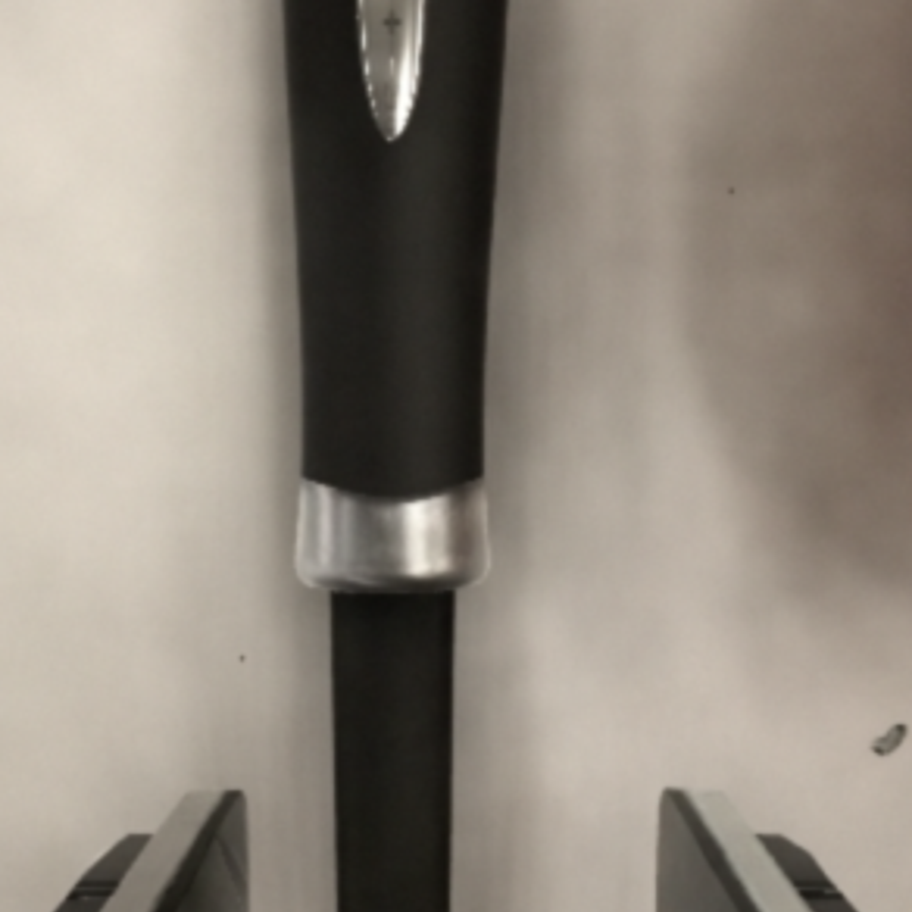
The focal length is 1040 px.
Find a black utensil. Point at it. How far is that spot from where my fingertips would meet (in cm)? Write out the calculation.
Where the fingertips would meet: pixel (449, 864), depth ≈ 12.4 cm
Black utensil: pixel (379, 407), depth ≈ 12.2 cm
Ahead = object depth − fingertip depth = 12.2 − 12.4 = -0.2 cm
Right of the fingertips ≈ -0.8 cm
Down from the fingertips ≈ -5.4 cm
Straight-line distance = √(ahead² + right² + down²) = √((-0.2)² + (-0.8)² + (-5.4)²) = 5.5 cm
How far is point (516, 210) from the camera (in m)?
0.150
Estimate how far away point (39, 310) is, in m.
0.150
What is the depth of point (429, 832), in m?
0.128
